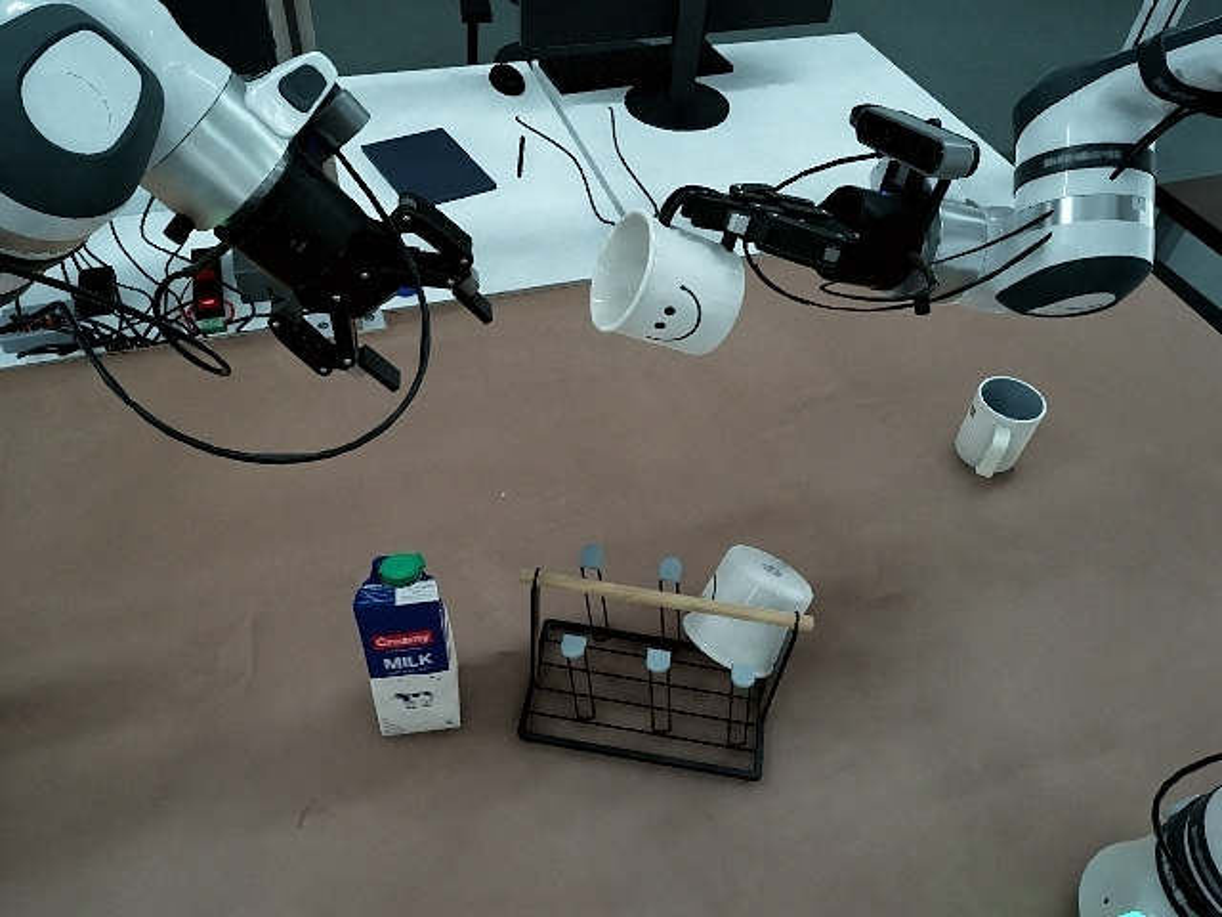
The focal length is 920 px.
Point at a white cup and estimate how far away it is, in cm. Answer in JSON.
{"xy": [644, 289], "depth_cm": 65.6}
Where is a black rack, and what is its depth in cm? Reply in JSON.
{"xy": [657, 660], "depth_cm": 77.2}
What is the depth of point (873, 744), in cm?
89.6
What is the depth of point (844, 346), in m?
1.31
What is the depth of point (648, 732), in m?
0.88
